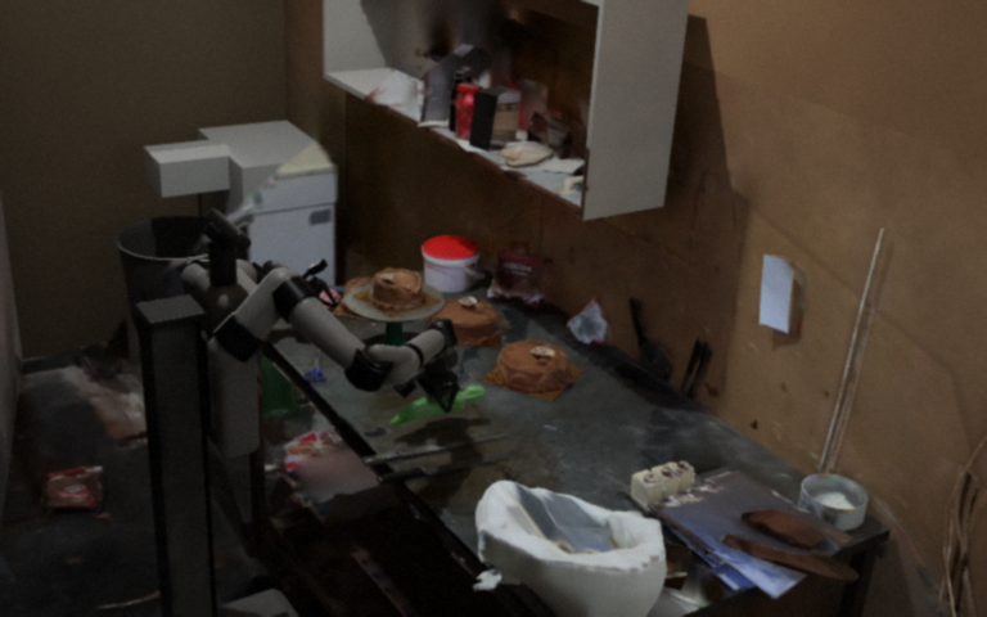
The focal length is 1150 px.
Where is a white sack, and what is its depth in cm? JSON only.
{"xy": [590, 575], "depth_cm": 206.2}
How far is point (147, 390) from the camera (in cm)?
257.1
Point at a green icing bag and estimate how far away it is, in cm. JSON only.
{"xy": [417, 409], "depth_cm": 275.5}
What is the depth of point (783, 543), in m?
2.408
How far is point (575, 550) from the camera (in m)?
2.205
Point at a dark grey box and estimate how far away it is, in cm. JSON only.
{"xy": [497, 102], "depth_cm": 315.3}
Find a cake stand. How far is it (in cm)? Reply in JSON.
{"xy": [391, 332], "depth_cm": 310.5}
